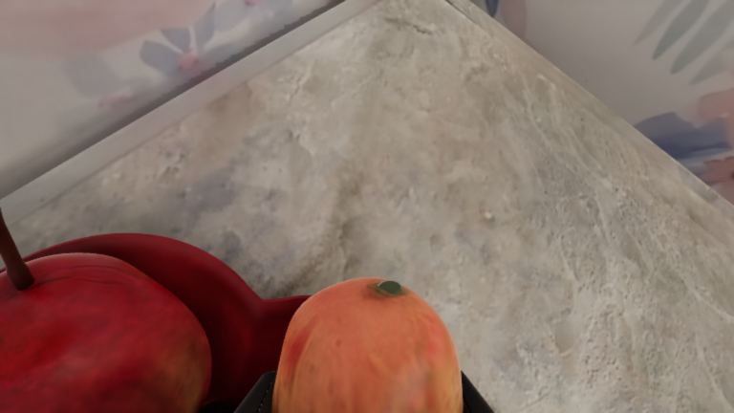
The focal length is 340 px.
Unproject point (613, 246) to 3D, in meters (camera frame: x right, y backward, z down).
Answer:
(0.147, -0.204, 0.024)

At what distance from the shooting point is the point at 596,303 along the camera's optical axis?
187 mm

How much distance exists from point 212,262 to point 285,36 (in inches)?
6.74

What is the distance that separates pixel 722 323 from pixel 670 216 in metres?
0.07

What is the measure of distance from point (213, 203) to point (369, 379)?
0.14 metres

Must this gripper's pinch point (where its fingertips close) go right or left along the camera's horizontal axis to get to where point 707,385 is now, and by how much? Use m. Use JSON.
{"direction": "right", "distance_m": 0.181}

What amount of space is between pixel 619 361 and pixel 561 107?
0.541ft

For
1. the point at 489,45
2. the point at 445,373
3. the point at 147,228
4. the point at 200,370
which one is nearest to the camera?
the point at 445,373

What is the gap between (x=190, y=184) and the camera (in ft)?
0.56

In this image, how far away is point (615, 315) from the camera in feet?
0.61

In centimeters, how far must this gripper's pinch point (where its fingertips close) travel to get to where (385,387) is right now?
3.5

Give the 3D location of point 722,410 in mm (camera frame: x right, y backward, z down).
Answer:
(183, -177, 105)

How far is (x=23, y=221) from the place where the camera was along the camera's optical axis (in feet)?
0.50

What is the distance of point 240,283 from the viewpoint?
0.11 metres

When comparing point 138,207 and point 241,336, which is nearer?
point 241,336

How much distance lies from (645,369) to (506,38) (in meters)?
0.23

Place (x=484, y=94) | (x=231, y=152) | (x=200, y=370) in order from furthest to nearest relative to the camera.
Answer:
1. (x=484, y=94)
2. (x=231, y=152)
3. (x=200, y=370)

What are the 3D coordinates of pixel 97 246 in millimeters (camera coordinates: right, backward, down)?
(-84, -106, 12)

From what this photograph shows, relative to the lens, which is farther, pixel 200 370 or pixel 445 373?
pixel 200 370

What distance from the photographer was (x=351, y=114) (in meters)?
0.21

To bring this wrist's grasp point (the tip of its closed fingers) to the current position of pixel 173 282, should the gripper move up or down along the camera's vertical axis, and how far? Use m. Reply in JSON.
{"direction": "up", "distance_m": 0.026}

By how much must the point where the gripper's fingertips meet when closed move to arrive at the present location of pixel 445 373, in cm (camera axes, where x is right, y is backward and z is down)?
(1.7, 2.5, -1.7)

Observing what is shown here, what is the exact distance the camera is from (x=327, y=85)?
0.697ft

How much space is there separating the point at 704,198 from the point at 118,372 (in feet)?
1.09

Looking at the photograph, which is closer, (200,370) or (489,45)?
(200,370)

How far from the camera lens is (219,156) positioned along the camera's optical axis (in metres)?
0.18

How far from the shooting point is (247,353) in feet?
0.39
